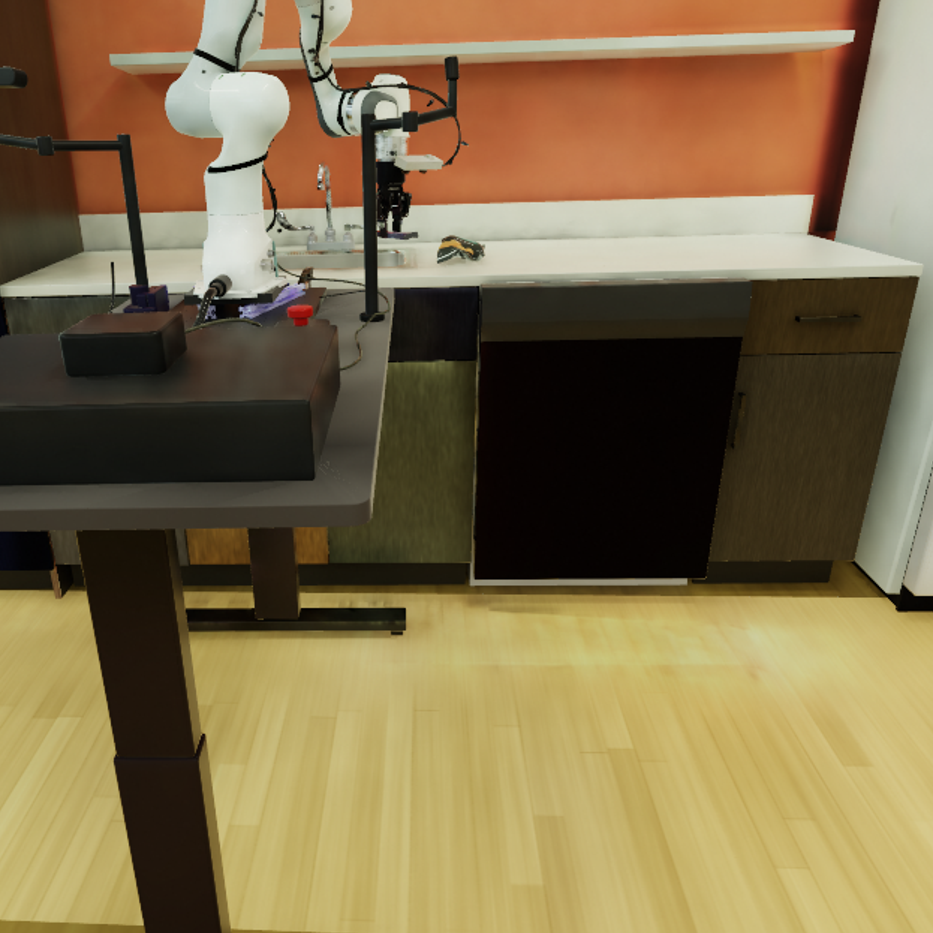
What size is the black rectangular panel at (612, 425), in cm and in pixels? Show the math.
True size ≈ 76.4 cm
Opposite edges: (609, 579), (616, 280)
Size in pixels = √((616 - 609)² + (579 - 280)²) = 299 px
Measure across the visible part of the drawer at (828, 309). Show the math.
True size ≈ 17.6 cm
Opposite edges: (828, 278), (830, 353)
Size in pixels = √((830 - 828)² + (353 - 278)²) = 75 px
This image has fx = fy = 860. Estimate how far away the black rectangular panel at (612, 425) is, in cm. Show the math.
Depth = focal length · true size / size in pixels = 860 · 76.4 / 299 = 219.7 cm
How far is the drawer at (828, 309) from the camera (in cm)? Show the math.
Depth = focal length · true size / size in pixels = 860 · 17.6 / 75 = 201.8 cm
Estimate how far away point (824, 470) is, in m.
2.155
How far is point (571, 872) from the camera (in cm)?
149.4
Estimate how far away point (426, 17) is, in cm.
232.9
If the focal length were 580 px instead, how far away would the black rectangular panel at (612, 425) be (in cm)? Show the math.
Depth = focal length · true size / size in pixels = 580 · 76.4 / 299 = 148.2 cm
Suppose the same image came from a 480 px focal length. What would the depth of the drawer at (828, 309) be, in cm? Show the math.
Depth = focal length · true size / size in pixels = 480 · 17.6 / 75 = 112.6 cm
